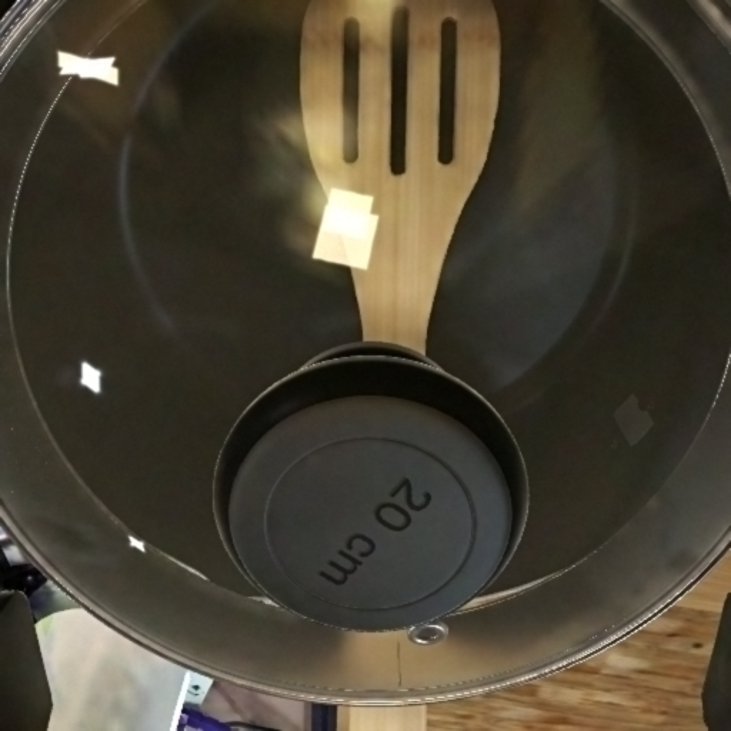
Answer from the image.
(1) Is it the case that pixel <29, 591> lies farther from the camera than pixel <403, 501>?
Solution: Yes
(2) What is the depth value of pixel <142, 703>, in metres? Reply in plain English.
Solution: Approximately 0.501 m.
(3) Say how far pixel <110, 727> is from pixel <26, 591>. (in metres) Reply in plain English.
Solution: I get 0.145 m.
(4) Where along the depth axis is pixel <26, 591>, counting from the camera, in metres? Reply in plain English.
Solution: 0.545 m or so.
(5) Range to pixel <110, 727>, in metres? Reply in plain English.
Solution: I'd estimate 0.474 m.
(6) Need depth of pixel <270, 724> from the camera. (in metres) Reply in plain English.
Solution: Looks like 0.668 m.
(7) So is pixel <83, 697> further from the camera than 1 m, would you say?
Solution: No
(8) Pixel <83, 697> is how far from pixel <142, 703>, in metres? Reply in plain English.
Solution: Just about 0.046 m.
